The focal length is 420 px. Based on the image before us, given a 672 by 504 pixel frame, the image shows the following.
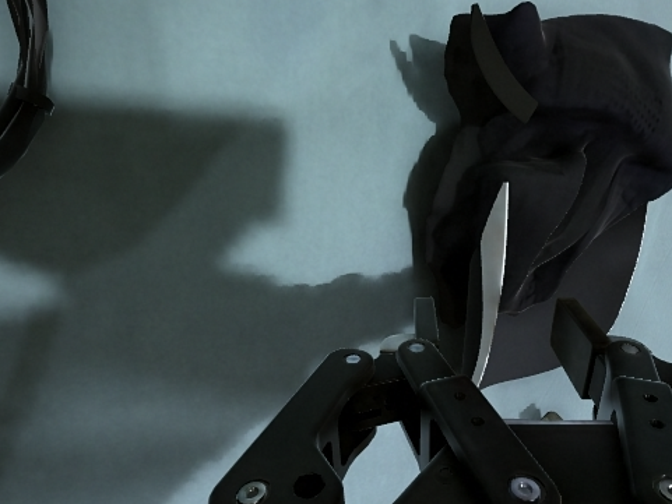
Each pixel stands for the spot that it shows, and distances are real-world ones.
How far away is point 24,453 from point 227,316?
92 millimetres

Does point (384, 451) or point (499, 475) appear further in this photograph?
point (384, 451)

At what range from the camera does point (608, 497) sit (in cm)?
6.6

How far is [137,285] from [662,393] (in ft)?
0.601

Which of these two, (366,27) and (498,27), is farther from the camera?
(366,27)

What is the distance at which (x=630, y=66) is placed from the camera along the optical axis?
0.575 ft

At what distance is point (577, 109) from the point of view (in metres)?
0.170

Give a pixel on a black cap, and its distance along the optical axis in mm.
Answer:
[509,250], 195 mm

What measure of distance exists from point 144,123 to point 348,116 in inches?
3.15

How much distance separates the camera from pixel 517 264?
20.1cm

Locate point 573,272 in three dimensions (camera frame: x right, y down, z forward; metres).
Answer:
(0.154, 0.013, 0.250)

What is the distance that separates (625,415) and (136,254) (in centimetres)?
17.5

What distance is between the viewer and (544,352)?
0.263m

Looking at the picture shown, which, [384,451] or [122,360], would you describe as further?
[384,451]

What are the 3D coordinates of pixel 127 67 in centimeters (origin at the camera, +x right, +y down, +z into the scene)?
(-6.8, -6.1, 16.6)

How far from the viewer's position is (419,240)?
233 millimetres

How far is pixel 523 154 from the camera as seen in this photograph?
7.50 inches

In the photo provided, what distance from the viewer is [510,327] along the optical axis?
0.845 ft
